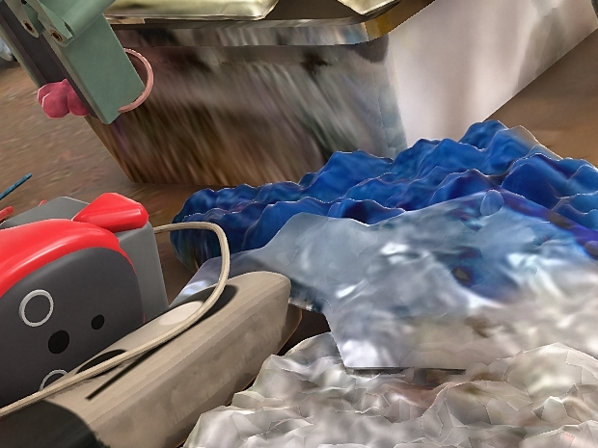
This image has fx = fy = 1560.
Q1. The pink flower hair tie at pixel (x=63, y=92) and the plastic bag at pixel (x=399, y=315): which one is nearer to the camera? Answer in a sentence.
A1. Out of the pink flower hair tie at pixel (x=63, y=92) and the plastic bag at pixel (x=399, y=315), closest to the camera is the plastic bag.

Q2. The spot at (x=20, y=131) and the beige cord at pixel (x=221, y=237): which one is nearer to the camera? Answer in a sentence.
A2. Out of the spot at (x=20, y=131) and the beige cord at pixel (x=221, y=237), closest to the camera is the beige cord at pixel (x=221, y=237).

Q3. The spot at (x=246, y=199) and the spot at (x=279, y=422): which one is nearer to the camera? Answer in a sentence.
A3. Out of the spot at (x=246, y=199) and the spot at (x=279, y=422), closest to the camera is the spot at (x=279, y=422).

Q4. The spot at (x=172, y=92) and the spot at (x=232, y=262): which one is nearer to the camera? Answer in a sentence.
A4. Out of the spot at (x=172, y=92) and the spot at (x=232, y=262), closest to the camera is the spot at (x=232, y=262).

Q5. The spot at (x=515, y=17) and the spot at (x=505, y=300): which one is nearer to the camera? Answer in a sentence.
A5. Out of the spot at (x=515, y=17) and the spot at (x=505, y=300), closest to the camera is the spot at (x=505, y=300).

